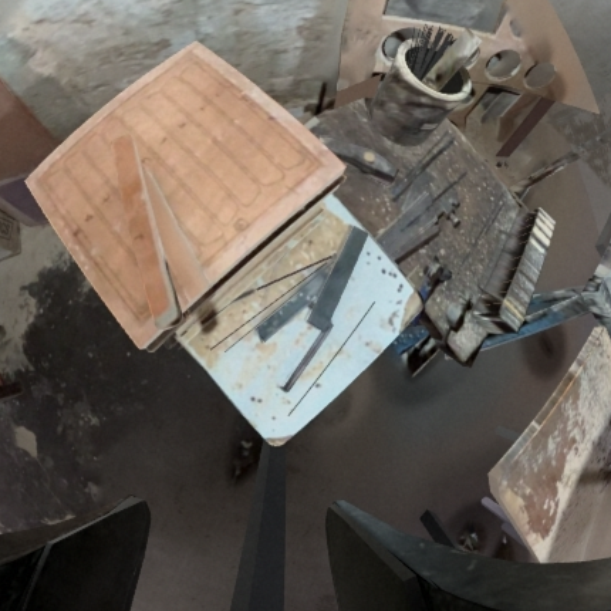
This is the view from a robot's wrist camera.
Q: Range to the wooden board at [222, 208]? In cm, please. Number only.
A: 28
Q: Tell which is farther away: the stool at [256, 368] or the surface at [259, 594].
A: stool at [256, 368]
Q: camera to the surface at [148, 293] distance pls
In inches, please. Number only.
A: 10
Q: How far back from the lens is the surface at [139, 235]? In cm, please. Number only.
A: 26
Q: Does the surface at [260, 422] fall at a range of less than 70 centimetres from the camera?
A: yes
